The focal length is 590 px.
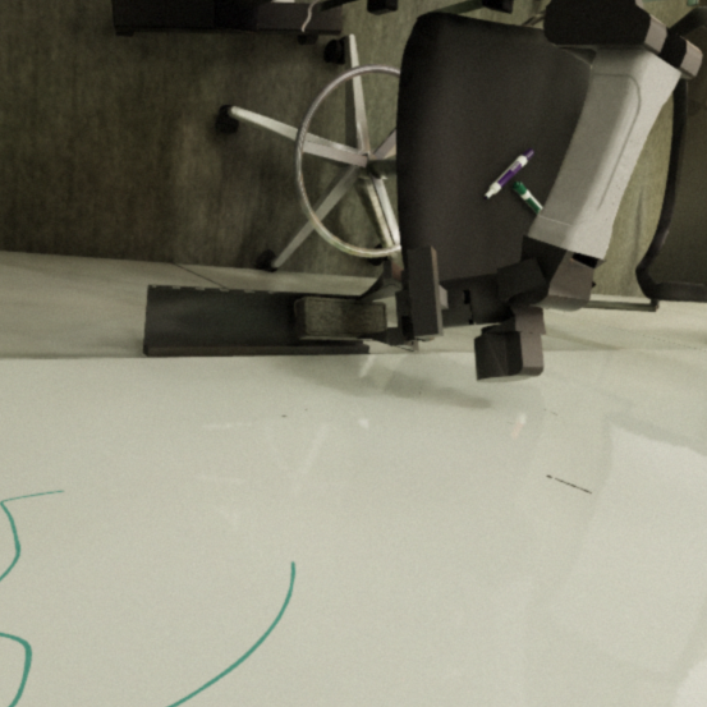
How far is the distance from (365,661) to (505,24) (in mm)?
1042

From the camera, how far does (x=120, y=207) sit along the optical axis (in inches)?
56.87

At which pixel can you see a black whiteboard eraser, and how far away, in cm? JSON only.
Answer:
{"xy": [331, 321], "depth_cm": 73.7}

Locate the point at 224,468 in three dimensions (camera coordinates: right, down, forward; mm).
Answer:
(-91, 81, 417)

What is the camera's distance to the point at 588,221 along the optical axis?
0.558 metres

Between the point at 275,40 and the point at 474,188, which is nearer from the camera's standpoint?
the point at 474,188

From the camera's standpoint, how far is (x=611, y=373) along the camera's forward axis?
0.938 metres

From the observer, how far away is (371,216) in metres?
1.719

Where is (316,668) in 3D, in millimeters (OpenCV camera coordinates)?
(-15, 131, 249)

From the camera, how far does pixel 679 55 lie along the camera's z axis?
0.532m

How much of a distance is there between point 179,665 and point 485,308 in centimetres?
49.2

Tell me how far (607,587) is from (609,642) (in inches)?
2.04

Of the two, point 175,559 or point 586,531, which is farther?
point 586,531

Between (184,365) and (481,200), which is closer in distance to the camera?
(184,365)

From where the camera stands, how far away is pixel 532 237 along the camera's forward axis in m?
0.592

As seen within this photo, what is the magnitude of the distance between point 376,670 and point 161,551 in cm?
12.8

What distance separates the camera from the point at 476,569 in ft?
1.114

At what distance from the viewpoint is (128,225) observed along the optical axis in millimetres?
1466
